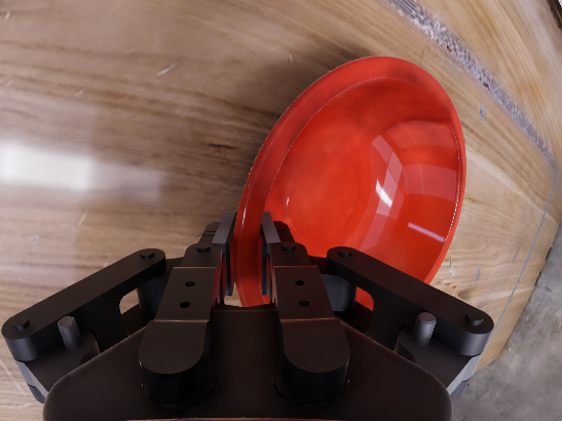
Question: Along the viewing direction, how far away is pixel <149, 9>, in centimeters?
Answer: Pixel <149, 9> sits about 13.0 centimeters away.

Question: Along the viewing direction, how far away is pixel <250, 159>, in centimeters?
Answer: Pixel <250, 159> sits about 18.4 centimeters away.

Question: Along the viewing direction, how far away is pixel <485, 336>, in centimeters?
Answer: Pixel <485, 336> sits about 7.0 centimeters away.

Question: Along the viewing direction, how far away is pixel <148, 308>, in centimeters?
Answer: Pixel <148, 308> sits about 10.5 centimeters away.

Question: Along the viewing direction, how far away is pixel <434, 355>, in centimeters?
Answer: Pixel <434, 355> sits about 7.4 centimeters away.

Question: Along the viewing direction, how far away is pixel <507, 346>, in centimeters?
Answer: Pixel <507, 346> sits about 73.5 centimeters away.

